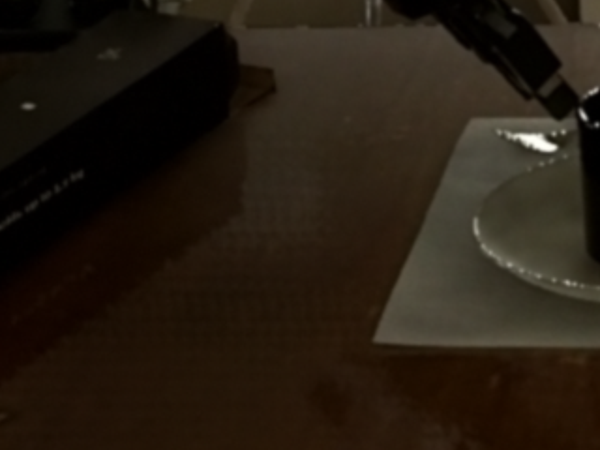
the white plate near (x=542, y=246) distance from viewpoint (m)	2.57
the surface at (x=540, y=439) depth from viewpoint (m)	2.36
lens-to-black long box near (x=141, y=74) distance (m)	2.73
viewer distance to the surface at (x=240, y=270) (m)	2.60
the surface at (x=55, y=411) z distance from camera (m)	2.44
